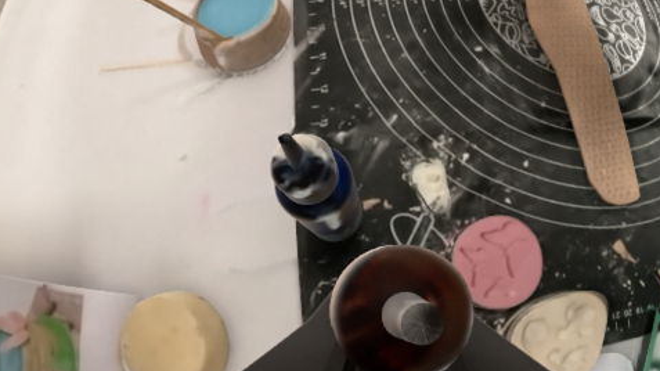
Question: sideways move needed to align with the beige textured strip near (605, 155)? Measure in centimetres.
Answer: 14.1 cm to the right

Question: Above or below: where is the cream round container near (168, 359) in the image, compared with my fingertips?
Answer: below

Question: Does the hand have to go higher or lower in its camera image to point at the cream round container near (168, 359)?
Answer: down

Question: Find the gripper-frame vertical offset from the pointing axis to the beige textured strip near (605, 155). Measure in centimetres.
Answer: 2.2 cm down

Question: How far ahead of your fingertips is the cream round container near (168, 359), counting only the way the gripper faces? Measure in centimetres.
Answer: 3.7 cm

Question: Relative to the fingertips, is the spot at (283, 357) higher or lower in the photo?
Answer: lower

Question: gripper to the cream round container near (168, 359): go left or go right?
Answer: left

